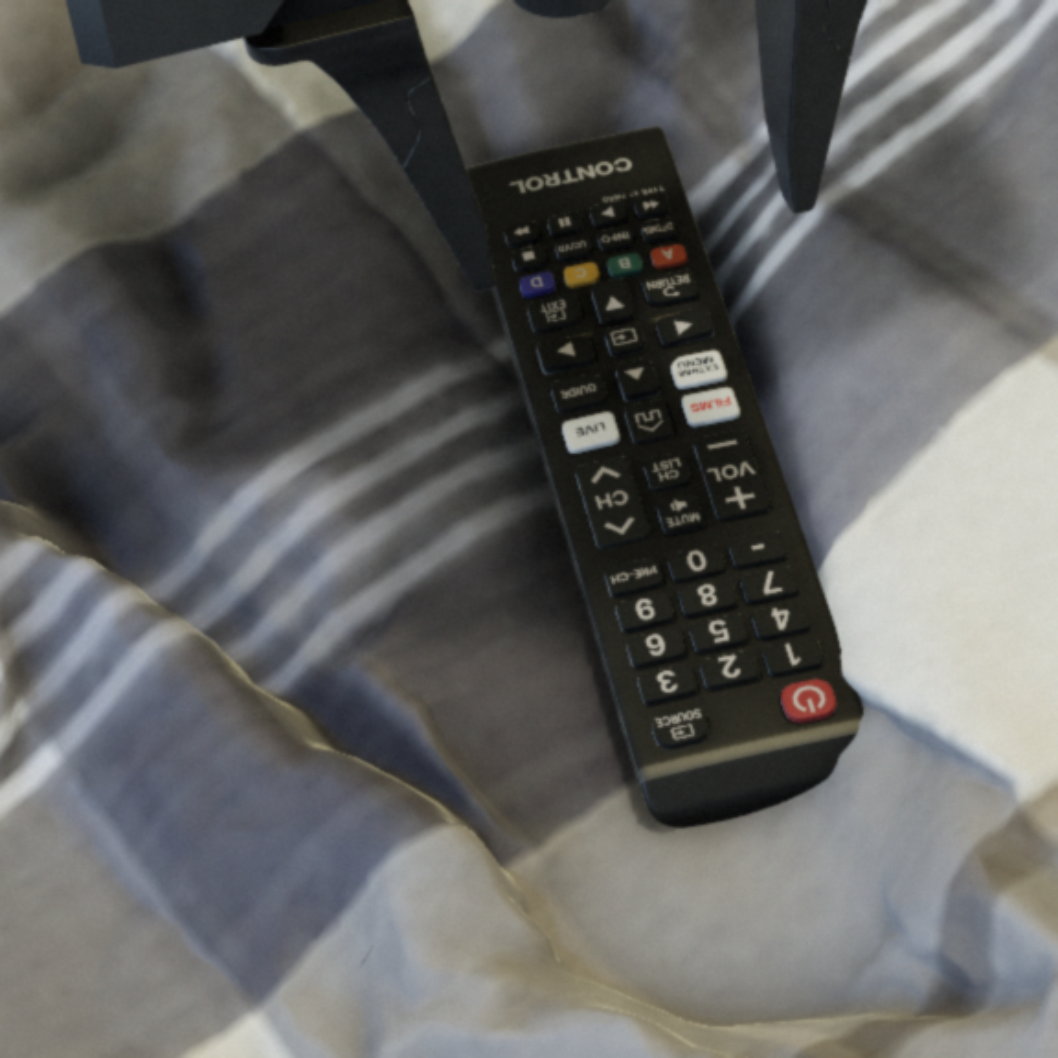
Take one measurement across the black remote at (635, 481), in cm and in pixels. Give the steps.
Actual span ≈ 4.3 cm
Edges: (556, 505), (771, 442)
Apparent span = √((771 - 556)² + (505 - 442)²) = 224 px
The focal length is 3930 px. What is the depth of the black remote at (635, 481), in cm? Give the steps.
Distance from the camera = focal length × actual span / apparent span = 3930 × 4.3 / 224 = 75.4 cm
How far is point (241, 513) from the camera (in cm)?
74.8
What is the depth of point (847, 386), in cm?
75.4
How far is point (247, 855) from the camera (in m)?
0.696
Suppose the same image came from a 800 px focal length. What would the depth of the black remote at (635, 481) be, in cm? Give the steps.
Distance from the camera = focal length × actual span / apparent span = 800 × 4.3 / 224 = 15.4 cm
